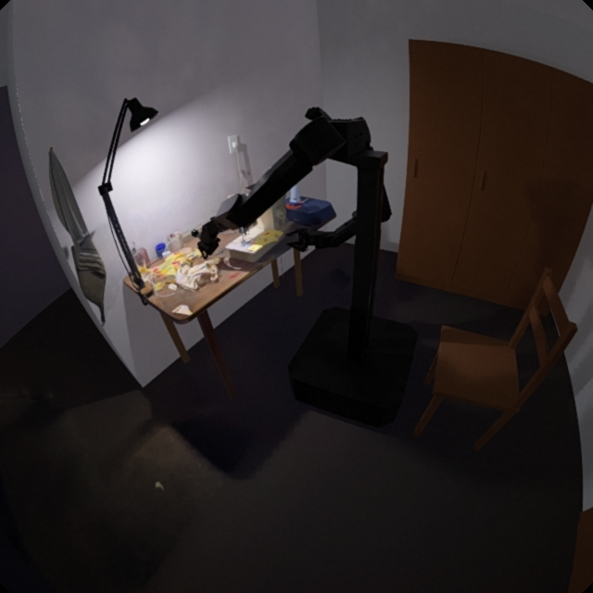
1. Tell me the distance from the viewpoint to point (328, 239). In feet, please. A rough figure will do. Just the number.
4
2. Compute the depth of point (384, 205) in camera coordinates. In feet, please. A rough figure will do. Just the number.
4
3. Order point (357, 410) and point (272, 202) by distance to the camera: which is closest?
point (272, 202)
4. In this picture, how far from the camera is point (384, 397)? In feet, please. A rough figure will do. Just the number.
4
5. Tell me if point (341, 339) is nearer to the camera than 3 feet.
No.
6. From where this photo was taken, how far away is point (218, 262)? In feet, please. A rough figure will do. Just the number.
4
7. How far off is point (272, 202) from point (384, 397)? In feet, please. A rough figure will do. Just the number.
3
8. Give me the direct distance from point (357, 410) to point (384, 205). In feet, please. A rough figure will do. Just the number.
3
